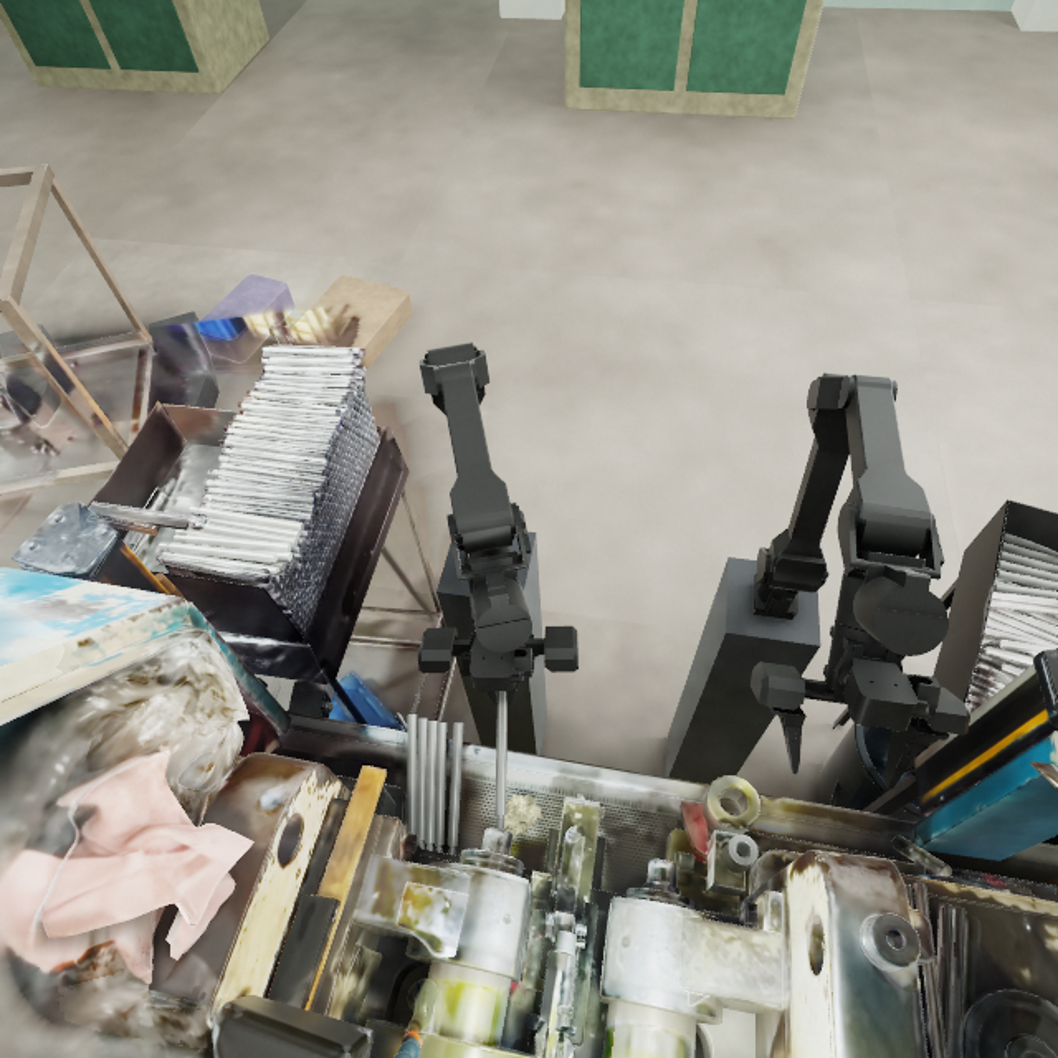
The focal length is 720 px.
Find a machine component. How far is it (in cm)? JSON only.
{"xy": [359, 977], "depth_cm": 68.8}
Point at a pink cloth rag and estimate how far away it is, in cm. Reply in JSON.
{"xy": [116, 873], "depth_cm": 50.7}
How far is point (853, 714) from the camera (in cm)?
62.3
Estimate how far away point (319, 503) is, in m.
1.047
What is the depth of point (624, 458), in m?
2.414
